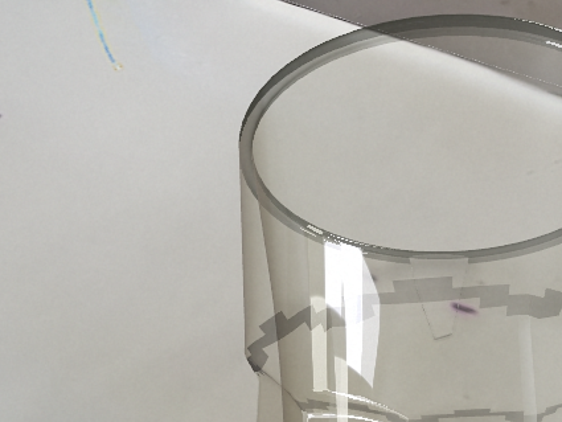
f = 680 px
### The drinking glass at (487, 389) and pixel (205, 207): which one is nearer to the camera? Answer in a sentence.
It's the drinking glass at (487, 389).

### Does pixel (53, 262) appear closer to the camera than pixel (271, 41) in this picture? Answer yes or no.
Yes.

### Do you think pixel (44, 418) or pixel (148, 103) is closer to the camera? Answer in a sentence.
Pixel (44, 418) is nearer.

